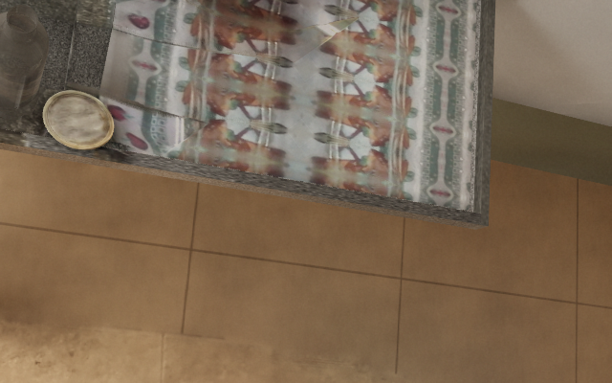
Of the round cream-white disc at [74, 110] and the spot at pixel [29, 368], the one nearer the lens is the round cream-white disc at [74, 110].
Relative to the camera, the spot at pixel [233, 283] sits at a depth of 7.3 feet.
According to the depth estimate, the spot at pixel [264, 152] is 4.7 feet from the camera.
